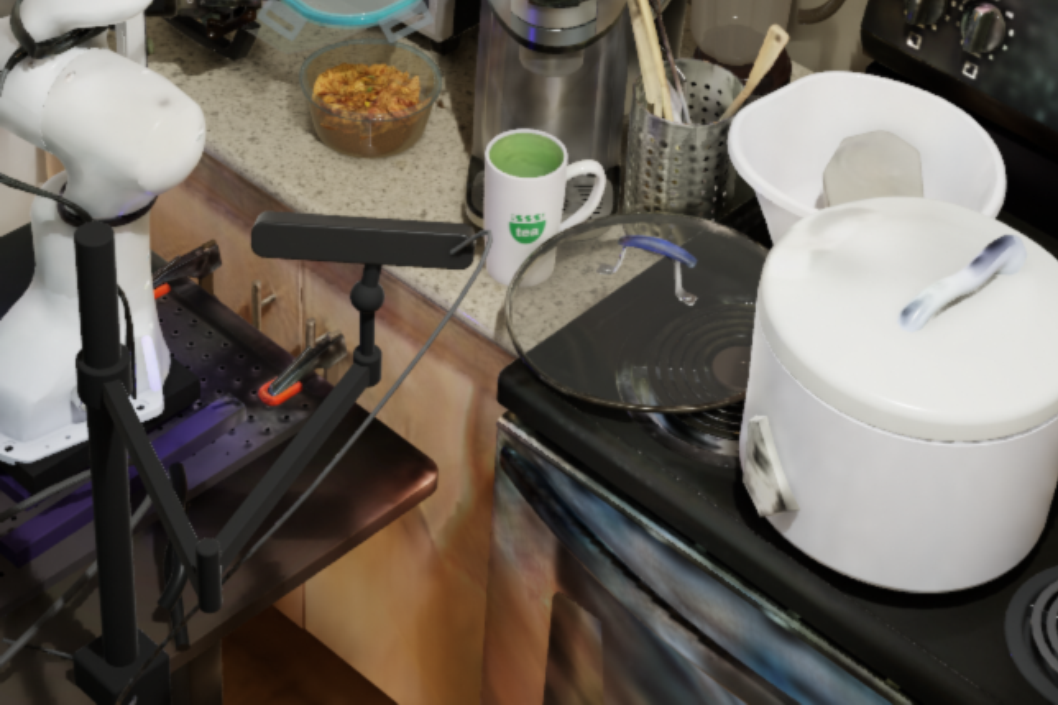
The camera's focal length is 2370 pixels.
width of the clear bowl seen at 383,129 = 0.5 ft
the clear bowl seen at 383,129 range from camera = 8.5 ft
the white rice cooker depth value = 6.5 ft
